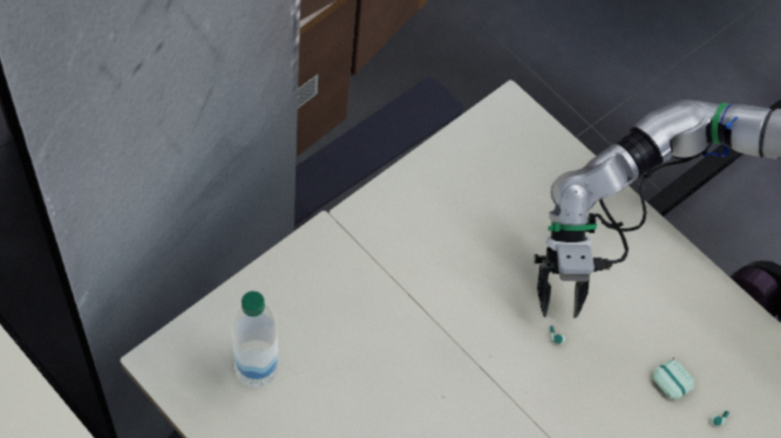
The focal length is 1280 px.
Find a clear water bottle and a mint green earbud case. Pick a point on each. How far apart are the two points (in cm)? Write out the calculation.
Clear water bottle: pixel (250, 350), depth ≈ 173.9 cm
Mint green earbud case: pixel (672, 383), depth ≈ 186.6 cm
Gap across the image ≈ 60.7 cm
Depth gap = 186.6 − 173.9 = 12.7 cm
Total distance = √(gap across the image² + depth gap²) = √(60.7² + 12.7²) = 62.0 cm
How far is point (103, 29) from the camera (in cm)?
149.8
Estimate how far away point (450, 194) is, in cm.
201.5
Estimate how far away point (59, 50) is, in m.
1.438
